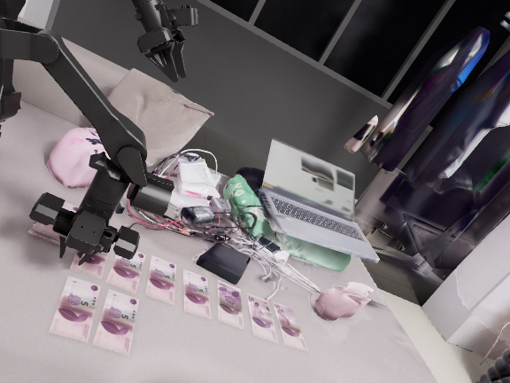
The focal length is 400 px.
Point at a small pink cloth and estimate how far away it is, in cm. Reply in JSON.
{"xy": [328, 302], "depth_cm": 104.3}
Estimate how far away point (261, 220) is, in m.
1.219
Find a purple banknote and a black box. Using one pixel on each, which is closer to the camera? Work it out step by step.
Purple banknote: pixel (81, 302), depth ≈ 70.4 cm
Black box: pixel (228, 261), depth ≈ 100.1 cm
Compare the depths: 70.4 < 100.1
Closer: purple banknote
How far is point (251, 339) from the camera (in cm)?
84.4
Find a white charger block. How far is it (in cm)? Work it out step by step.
Location: (187, 173)
Edges: (179, 172), (209, 172)
Apparent span = 209 - 179 = 30 px
Physical span ≈ 9.6 cm
Depth = focal length · physical span / apparent span = 400 · 9.6 / 30 = 128.0 cm
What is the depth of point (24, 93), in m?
1.289
